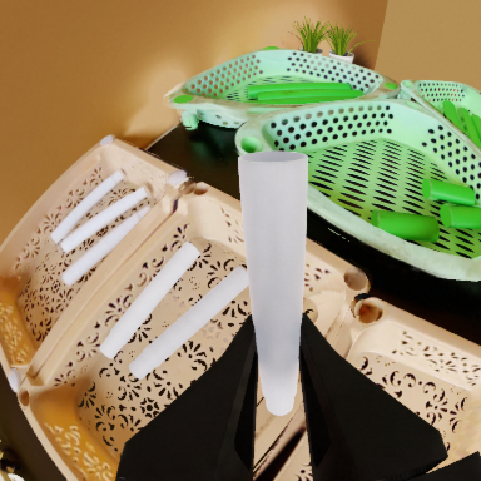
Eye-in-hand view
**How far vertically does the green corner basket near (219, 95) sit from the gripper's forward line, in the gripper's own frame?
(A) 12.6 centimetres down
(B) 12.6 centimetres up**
(B) 12.6 centimetres up

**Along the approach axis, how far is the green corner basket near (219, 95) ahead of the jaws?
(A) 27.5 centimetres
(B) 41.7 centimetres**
(B) 41.7 centimetres

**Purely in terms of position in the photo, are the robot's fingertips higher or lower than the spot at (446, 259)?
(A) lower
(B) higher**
(A) lower

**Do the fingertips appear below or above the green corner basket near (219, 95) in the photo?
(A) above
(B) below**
(B) below

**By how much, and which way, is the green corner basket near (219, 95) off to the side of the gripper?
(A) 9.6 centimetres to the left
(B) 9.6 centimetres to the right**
(A) 9.6 centimetres to the left

